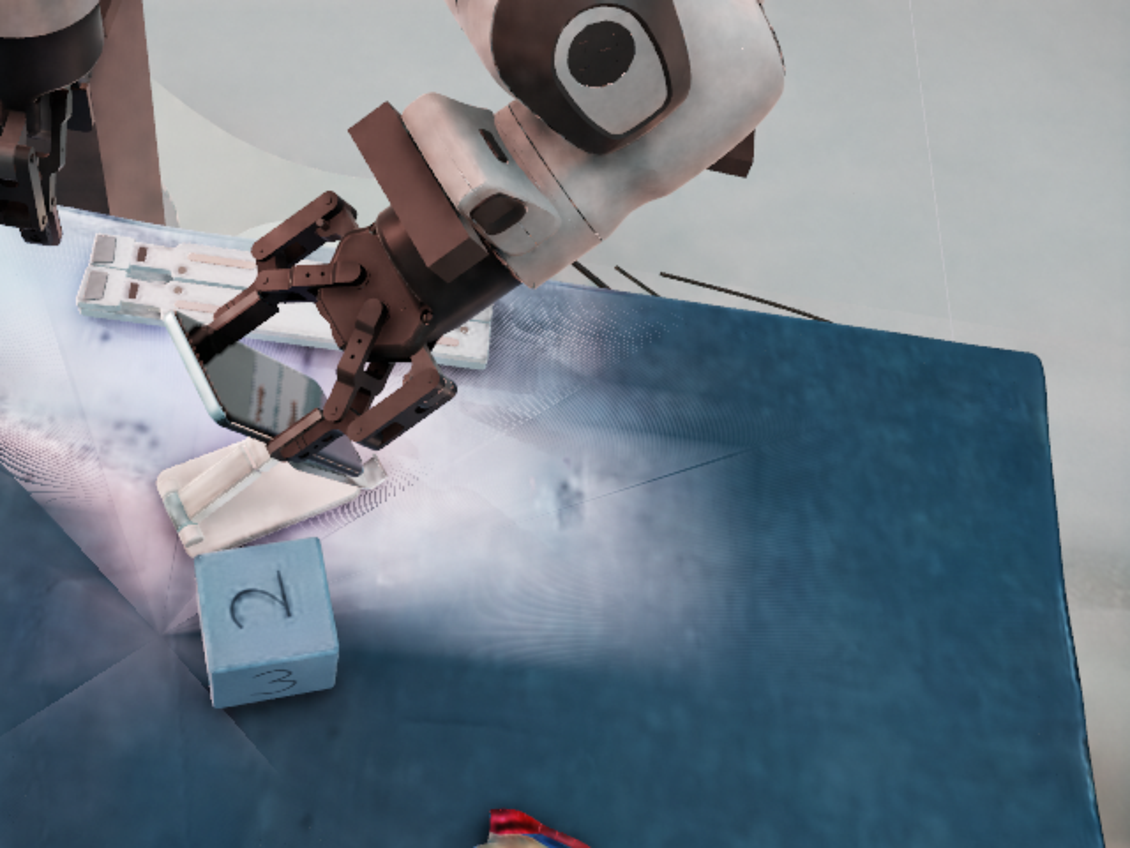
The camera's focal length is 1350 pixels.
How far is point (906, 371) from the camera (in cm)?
100.5
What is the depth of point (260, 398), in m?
0.74
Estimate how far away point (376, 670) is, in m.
0.82
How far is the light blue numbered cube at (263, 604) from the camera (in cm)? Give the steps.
Real size: about 9.2 cm
Opposite edges: (255, 545), (278, 697)
Size in pixels = sqrt((278 - 255)^2 + (697 - 545)^2) = 154 px
Depth = focal length * real size / size in pixels = 1350 * 9.2 / 154 = 80.6 cm
